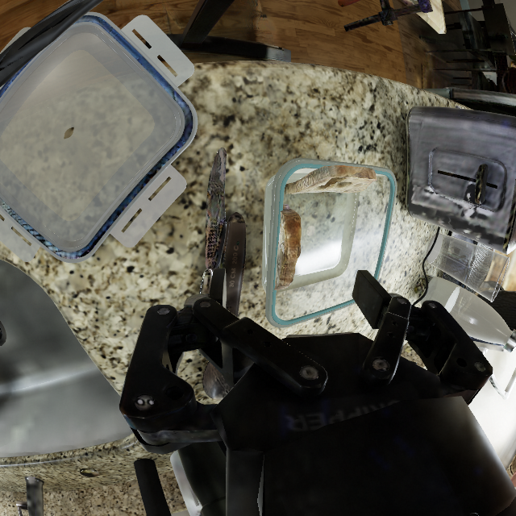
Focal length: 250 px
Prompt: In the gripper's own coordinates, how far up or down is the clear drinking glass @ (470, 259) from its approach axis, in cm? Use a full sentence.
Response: In the gripper's frame, the vertical correction needed to align with the clear drinking glass @ (470, 259) is 7.3 cm down.

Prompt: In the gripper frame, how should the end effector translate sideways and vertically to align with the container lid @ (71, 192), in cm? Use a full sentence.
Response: The in-plane displacement from the gripper axis to the container lid @ (71, 192) amounts to 17.5 cm to the left and 6.1 cm up.

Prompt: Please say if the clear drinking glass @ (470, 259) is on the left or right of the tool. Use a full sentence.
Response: The side of the gripper that the clear drinking glass @ (470, 259) is on is the right.

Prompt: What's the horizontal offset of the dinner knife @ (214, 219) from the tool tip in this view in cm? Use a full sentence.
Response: Compared with the fingertips, the dinner knife @ (214, 219) sits off to the side by 5.9 cm to the left.

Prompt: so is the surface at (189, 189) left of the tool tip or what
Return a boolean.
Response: True

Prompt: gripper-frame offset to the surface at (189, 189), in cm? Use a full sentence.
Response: The TCP reaches the surface at (189, 189) after a tool-frame translation of 8.0 cm to the left, 4.7 cm up and 7.5 cm forward.

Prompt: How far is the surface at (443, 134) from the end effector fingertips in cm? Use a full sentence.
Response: Right now, the surface at (443, 134) is 28.9 cm from the gripper tips.

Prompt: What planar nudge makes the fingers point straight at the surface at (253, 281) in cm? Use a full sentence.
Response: Relative to where the gripper currently aims, the surface at (253, 281) lies 2.1 cm to the left and 6.2 cm down.

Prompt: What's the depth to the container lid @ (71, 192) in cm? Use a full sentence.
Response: Measured from the camera, the container lid @ (71, 192) is 16.5 cm away.

